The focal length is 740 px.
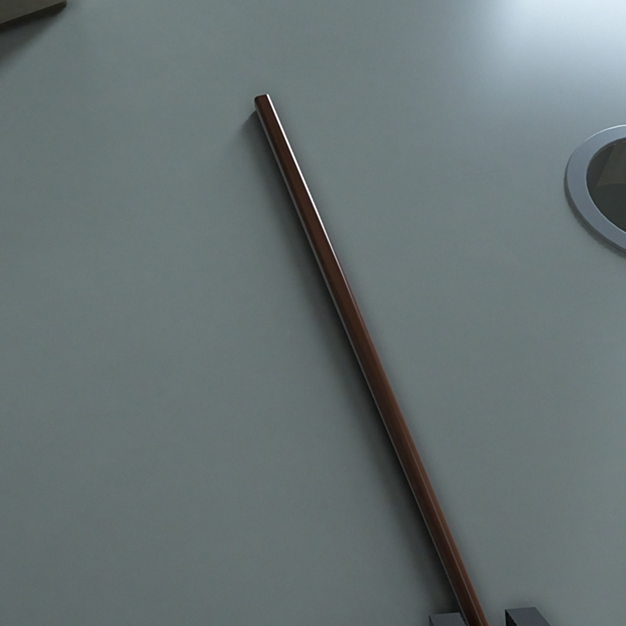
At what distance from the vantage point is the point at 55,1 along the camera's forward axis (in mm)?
349

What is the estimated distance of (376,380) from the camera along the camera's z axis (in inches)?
9.28

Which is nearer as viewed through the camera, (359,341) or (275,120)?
(359,341)

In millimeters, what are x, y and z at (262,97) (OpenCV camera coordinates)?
(-21, -90, 310)

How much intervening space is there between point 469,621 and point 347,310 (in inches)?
4.01

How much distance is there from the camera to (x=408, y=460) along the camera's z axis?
0.221 m

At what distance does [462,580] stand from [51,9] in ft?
1.022

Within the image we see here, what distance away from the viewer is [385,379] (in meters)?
0.236

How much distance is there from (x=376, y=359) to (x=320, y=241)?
0.170 ft

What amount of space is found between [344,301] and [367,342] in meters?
0.018

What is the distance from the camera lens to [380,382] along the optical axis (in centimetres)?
23.5

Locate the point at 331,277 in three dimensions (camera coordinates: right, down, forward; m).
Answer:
(0.007, -0.012, 0.258)

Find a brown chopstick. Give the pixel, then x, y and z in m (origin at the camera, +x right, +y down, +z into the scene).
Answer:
(327, 249), at (0.005, -0.023, 0.265)

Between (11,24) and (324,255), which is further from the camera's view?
(11,24)

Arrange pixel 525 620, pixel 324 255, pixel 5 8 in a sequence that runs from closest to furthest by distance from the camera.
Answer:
pixel 525 620 → pixel 324 255 → pixel 5 8

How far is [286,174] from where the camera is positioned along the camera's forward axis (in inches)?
11.27

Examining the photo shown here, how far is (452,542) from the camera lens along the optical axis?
0.683 ft

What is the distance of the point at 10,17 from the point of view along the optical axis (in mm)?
343
